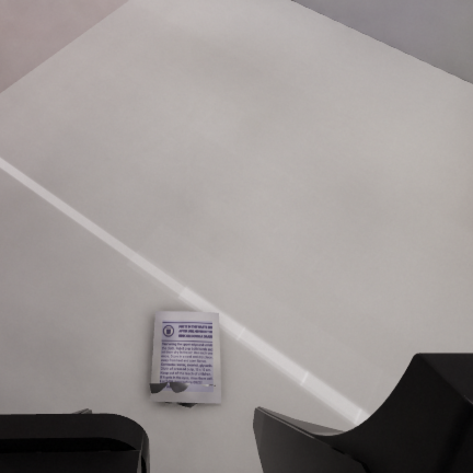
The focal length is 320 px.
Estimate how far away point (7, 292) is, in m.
0.23
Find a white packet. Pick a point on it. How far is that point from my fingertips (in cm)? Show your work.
Where the fingertips would meet: pixel (174, 416), depth ≈ 14.6 cm
White packet: pixel (186, 354), depth ≈ 20.7 cm
Forward = object depth - fingertip depth = 20.7 - 14.6 = 6.1 cm
Right of the fingertips ≈ 0.2 cm
Down from the fingertips ≈ -0.6 cm
Straight-line distance = √(forward² + right² + down²) = √(6.1² + 0.2² + (-0.6)²) = 6.1 cm
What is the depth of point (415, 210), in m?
0.27
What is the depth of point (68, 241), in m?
0.24
